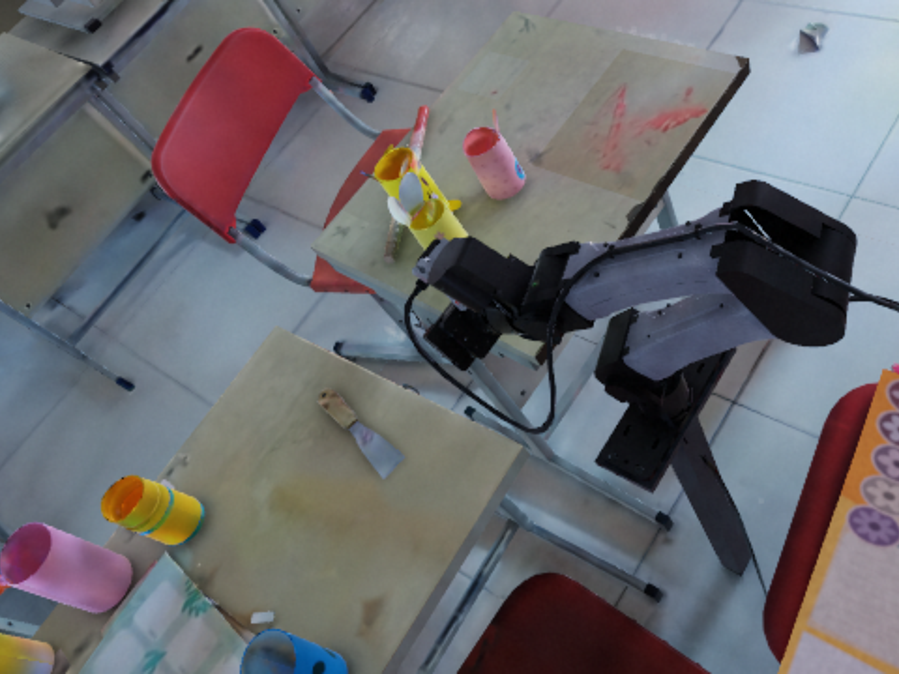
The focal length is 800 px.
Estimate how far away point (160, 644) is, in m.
1.009
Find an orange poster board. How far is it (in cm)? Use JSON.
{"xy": [877, 586], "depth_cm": 107.5}
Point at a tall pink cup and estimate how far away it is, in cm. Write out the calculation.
Location: (45, 566)
Edges: (47, 598), (60, 530)
Apparent size = sqrt((60 - 47)^2 + (598 - 530)^2) = 69 px
Physical size: about 8.6 cm
Depth = focal length * physical size / apparent size = 800 * 8.6 / 69 = 99.7 cm
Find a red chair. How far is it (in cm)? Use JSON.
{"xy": [242, 111], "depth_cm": 171.2}
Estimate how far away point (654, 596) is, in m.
1.502
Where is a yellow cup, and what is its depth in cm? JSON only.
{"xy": [130, 498], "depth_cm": 106.4}
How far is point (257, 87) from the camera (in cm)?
173.7
